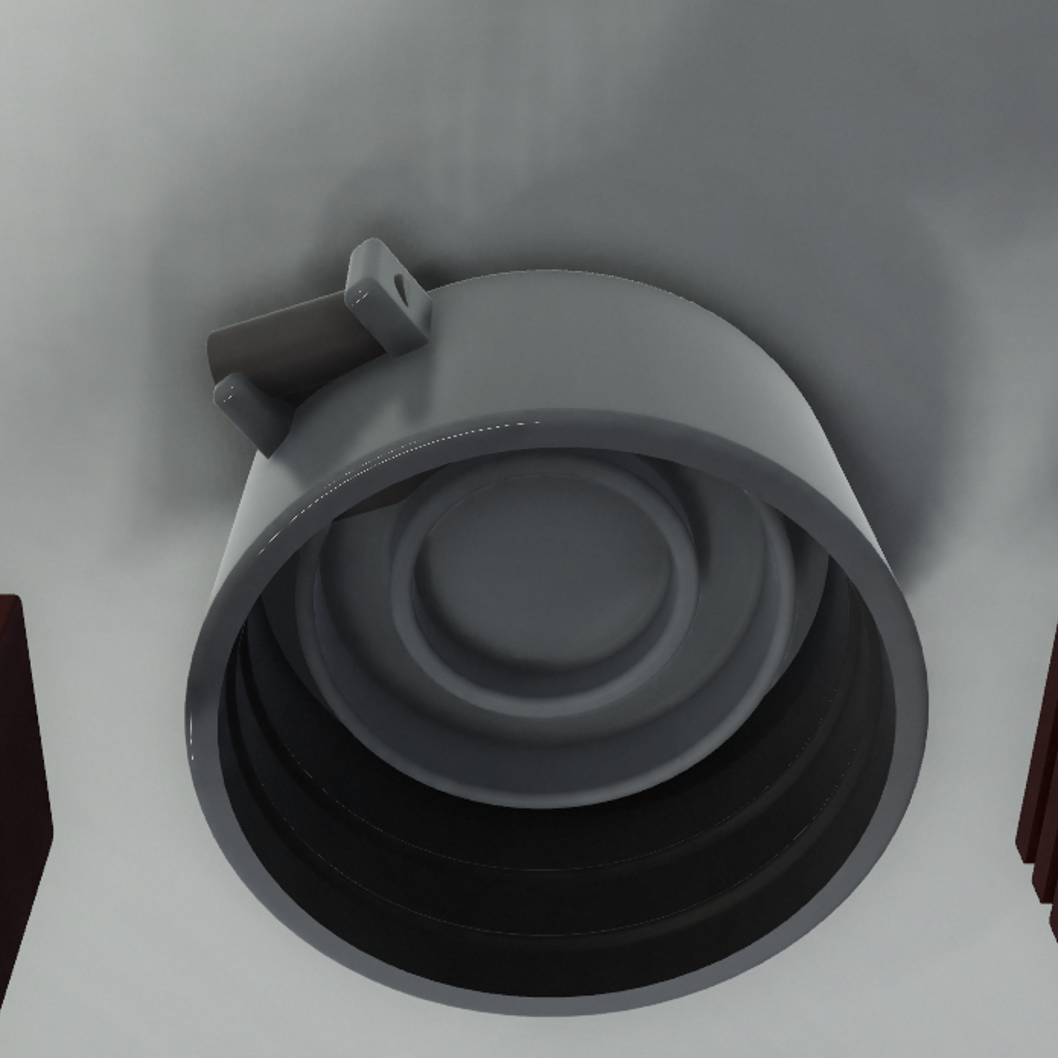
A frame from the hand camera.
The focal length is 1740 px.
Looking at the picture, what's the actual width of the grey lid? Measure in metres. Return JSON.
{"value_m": 0.050}

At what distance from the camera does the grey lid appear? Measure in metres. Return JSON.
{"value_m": 0.158}

